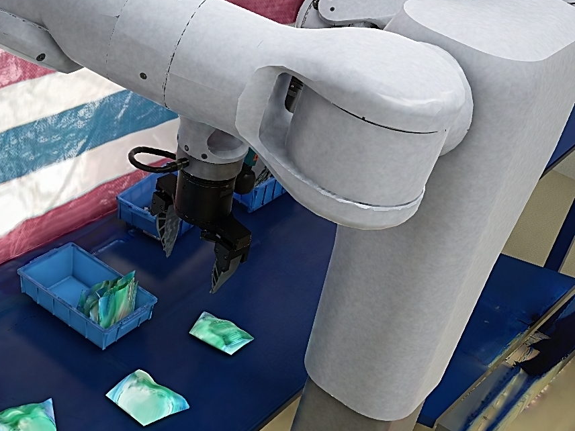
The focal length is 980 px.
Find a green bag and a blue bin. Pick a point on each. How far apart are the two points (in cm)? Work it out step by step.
Green bag: pixel (223, 340), depth ≈ 120.9 cm
Blue bin: pixel (56, 272), depth ≈ 124.3 cm
Difference in the image plane ≈ 22.8 cm
Depth difference = 124.3 − 120.9 = 3.4 cm
Distance = √(difference in the image plane² + depth difference²) = √(22.8² + 3.4²) = 23.1 cm
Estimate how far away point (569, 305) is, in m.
2.31
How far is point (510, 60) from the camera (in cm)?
75.0
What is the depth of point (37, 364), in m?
1.12
